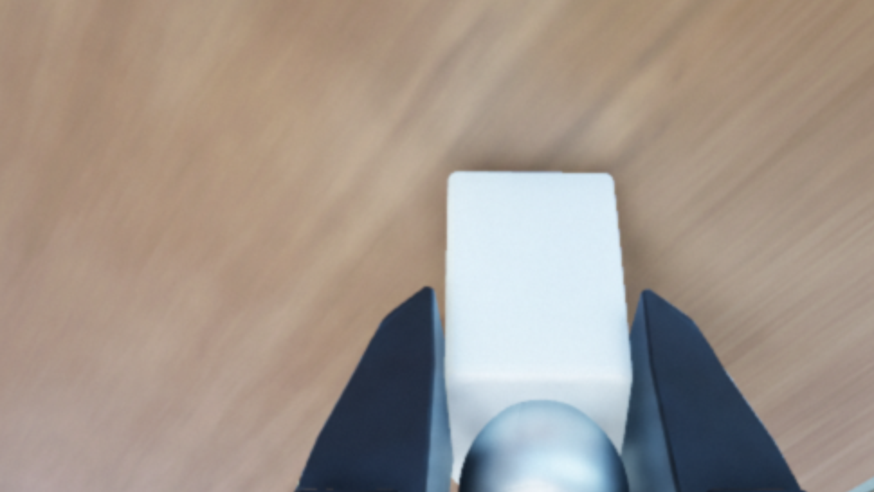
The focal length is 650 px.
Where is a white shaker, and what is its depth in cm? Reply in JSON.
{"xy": [510, 447], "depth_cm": 9.1}
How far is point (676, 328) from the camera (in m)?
0.101
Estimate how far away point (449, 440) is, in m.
0.105
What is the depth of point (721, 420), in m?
0.087
